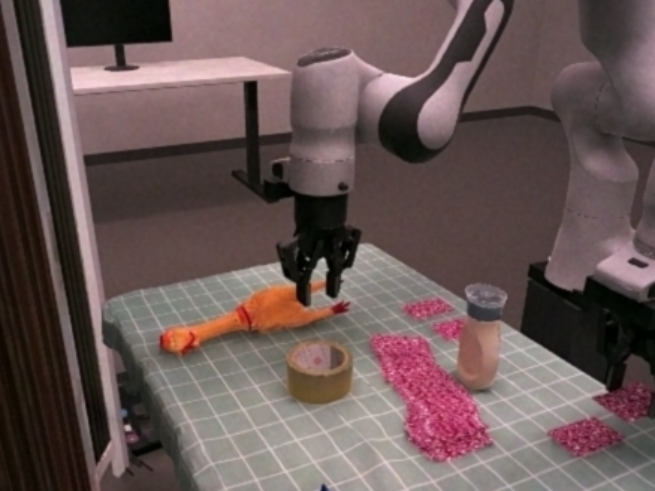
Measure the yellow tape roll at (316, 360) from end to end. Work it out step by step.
Real size ≈ 9.4 cm
Endpoints: (287, 372), (352, 372)
Size in the image = 352 - 287 = 65 px
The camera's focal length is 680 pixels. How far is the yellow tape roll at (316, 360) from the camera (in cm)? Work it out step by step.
Distance from the camera = focal length × real size / size in the image = 680 × 9.4 / 65 = 98.3 cm
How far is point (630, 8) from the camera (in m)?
1.015
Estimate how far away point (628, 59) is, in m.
1.051
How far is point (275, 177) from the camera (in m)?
0.965
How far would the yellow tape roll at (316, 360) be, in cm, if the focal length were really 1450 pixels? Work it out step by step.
Distance from the camera = focal length × real size / size in the image = 1450 × 9.4 / 65 = 209.7 cm
